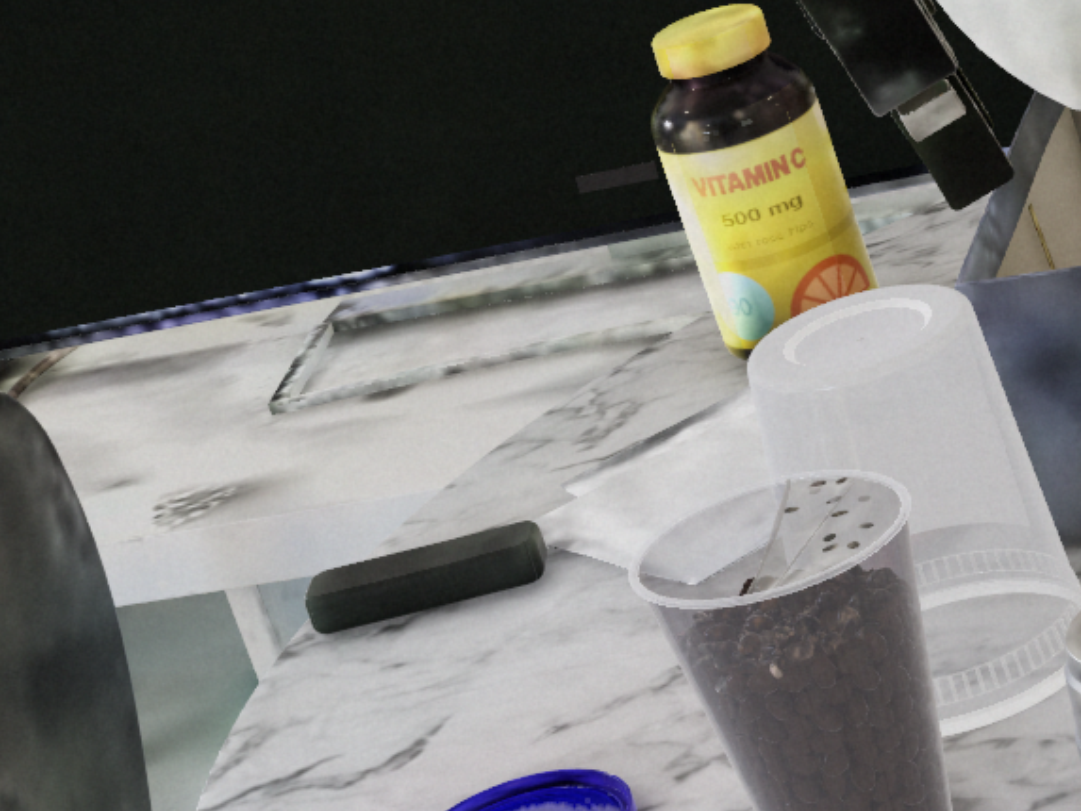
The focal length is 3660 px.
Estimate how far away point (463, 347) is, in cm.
232.2
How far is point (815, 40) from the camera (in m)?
2.225
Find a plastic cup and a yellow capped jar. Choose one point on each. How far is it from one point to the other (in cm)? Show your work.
Plastic cup: pixel (831, 779), depth: about 121.9 cm
Yellow capped jar: pixel (736, 182), depth: about 170.2 cm
Gap in the image plane: about 20.6 cm
Depth gap = 170.2 - 121.9 = 48.3 cm
Total distance = sqrt(gap in the image plane^2 + depth gap^2) = sqrt(20.6^2 + 48.3^2) = 52.5 cm
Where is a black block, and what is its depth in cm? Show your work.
Position in the image: (483, 559)
Edges: (305, 607), (547, 547)
Size in pixels = sqrt((547 - 305)^2 + (607 - 547)^2) = 249 px
True size: about 10.7 cm
Distance from the camera = focal length * true size / size in pixels = 3660 * 10.7 / 249 = 157.3 cm
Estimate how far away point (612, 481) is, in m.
1.642
